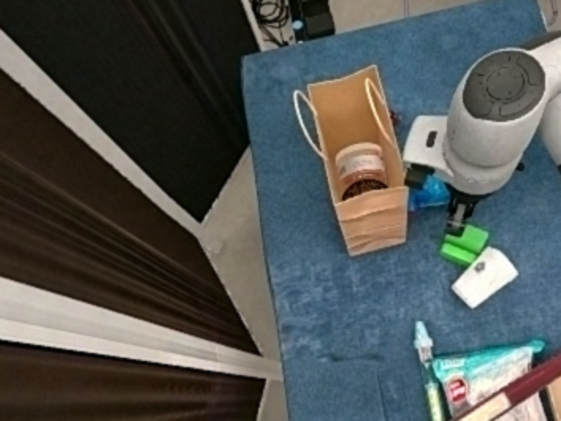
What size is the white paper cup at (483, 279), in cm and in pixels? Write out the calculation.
Physical size: about 9.7 cm
Edge pixels: (462, 300), (505, 258)
Size in pixels = sqrt((505 - 462)^2 + (300 - 258)^2) = 60 px
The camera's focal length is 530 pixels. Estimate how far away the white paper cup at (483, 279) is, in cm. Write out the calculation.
Distance = focal length * physical size / size in pixels = 530 * 9.7 / 60 = 85.7 cm
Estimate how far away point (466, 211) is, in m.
0.70
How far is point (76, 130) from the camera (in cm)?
99.6
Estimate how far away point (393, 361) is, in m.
0.92
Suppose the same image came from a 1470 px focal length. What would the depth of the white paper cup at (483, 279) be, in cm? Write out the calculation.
Distance = focal length * physical size / size in pixels = 1470 * 9.7 / 60 = 237.6 cm
